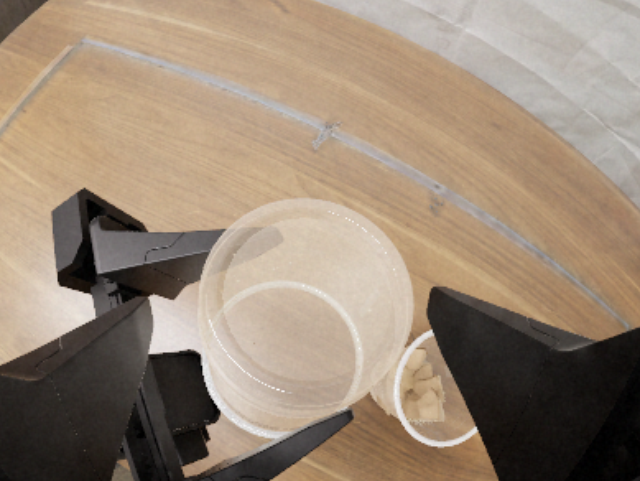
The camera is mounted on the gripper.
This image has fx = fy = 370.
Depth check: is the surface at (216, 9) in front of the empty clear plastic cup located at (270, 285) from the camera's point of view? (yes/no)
no
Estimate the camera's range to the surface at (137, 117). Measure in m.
0.432 m
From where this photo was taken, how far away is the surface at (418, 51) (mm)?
556 mm
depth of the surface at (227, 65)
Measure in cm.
48.3 cm
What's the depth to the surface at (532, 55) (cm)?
46.8 cm
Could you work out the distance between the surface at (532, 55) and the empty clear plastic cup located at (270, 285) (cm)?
59.5 cm
